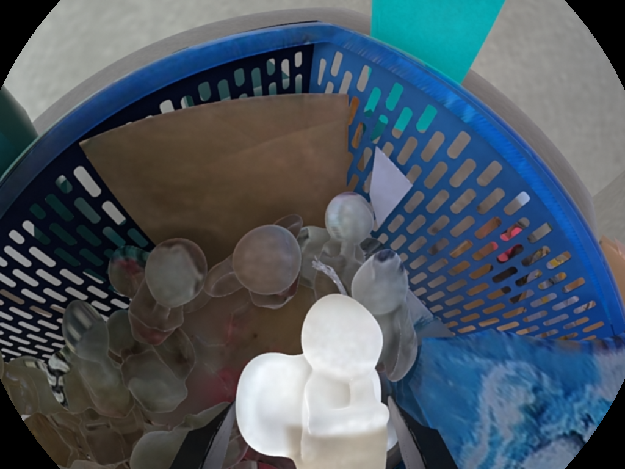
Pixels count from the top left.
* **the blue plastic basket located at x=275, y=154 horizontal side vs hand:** Left.
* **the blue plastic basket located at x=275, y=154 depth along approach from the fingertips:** 0.071 metres.
